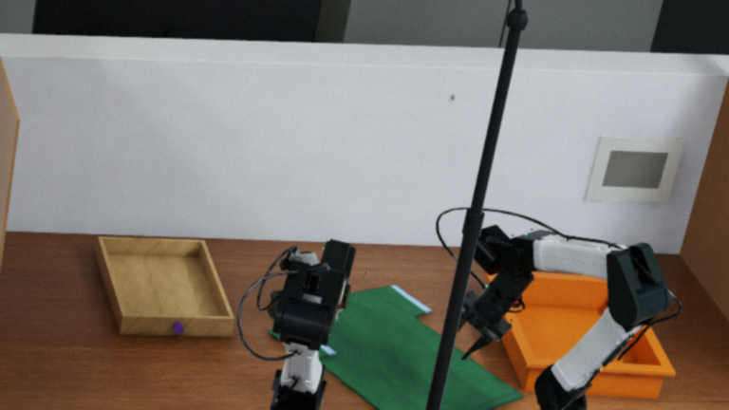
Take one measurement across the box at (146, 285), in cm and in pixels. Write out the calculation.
True size ≈ 22.3 cm
Edge pixels: (104, 285), (223, 287)
Size in the image = sqrt((223 - 104)^2 + (287 - 285)^2) = 119 px
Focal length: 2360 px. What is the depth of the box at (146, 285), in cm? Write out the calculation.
Distance from the camera = focal length * true size / size in the image = 2360 * 22.3 / 119 = 442.3 cm
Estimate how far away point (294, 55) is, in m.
4.610
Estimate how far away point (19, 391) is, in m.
4.110
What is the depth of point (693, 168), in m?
4.939
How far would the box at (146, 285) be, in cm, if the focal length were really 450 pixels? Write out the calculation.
Distance from the camera = focal length * true size / size in the image = 450 * 22.3 / 119 = 84.3 cm
